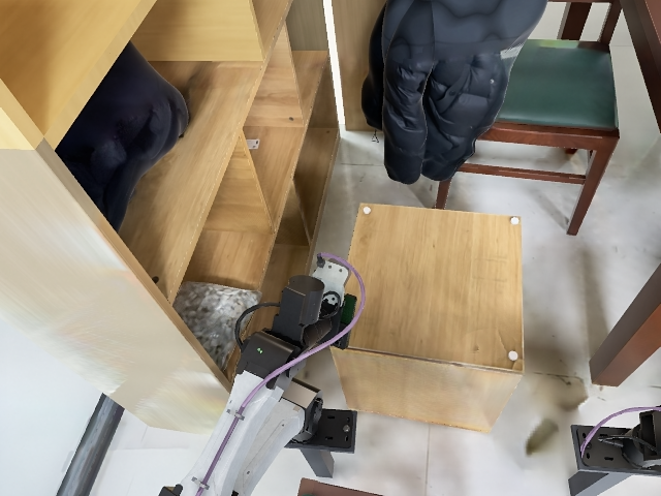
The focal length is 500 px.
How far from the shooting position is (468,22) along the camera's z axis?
113.7cm

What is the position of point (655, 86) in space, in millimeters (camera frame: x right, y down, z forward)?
(706, -351, 1087)

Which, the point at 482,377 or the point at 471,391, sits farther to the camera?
the point at 471,391

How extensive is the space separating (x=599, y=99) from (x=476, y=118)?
363 millimetres

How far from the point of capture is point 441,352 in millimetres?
1004

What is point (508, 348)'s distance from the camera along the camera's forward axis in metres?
0.993

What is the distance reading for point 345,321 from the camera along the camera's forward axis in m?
0.885

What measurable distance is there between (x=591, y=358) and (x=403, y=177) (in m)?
0.720

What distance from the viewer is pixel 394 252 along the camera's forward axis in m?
1.154

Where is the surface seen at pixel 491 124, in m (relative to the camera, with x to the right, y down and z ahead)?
(0.429, -0.330, 1.336)

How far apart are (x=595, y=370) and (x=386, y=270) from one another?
2.215ft

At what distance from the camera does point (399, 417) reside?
1363 mm

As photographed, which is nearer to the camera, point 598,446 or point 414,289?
point 598,446

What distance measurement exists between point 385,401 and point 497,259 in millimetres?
459

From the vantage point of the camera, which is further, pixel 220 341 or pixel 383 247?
pixel 383 247

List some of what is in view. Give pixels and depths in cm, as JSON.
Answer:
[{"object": "light wooden box", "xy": [452, 264], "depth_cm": 111.8}, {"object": "wooden chair", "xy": [578, 98], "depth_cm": 137.5}, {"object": "black puffer jacket", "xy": [452, 89], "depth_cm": 124.1}]

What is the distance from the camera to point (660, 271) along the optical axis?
3.302ft

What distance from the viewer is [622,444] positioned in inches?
35.46
